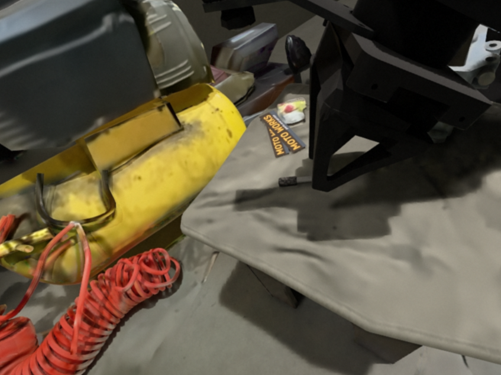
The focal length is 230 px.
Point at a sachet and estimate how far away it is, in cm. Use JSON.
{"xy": [290, 107], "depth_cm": 33.7}
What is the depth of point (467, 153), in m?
0.225
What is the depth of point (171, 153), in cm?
48.7
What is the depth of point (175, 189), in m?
0.519
